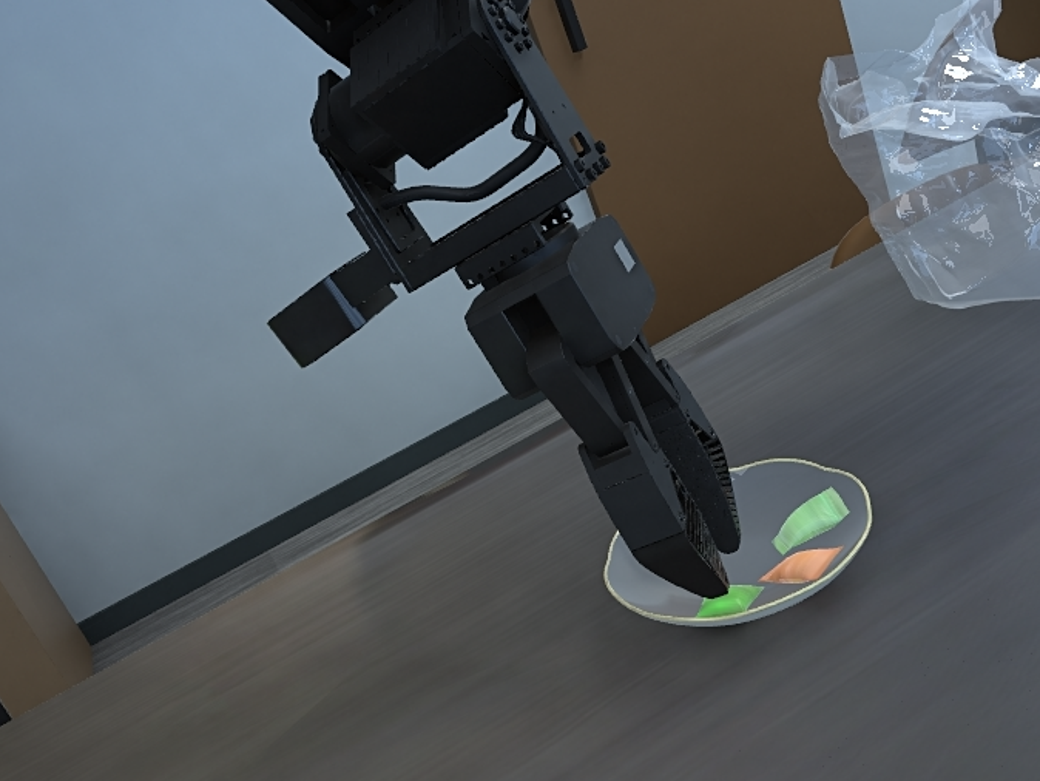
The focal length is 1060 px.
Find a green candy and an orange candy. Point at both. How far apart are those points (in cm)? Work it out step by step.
Green candy: pixel (800, 527), depth ≈ 60.4 cm
Orange candy: pixel (806, 562), depth ≈ 56.6 cm
Gap across the image ≈ 1.6 cm
Depth gap = 60.4 − 56.6 = 3.8 cm
Straight-line distance = √(gap across the image² + depth gap²) = √(1.6² + 3.8²) = 4.1 cm
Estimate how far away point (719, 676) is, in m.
0.543
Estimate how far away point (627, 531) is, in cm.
45.5
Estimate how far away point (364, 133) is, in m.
0.448
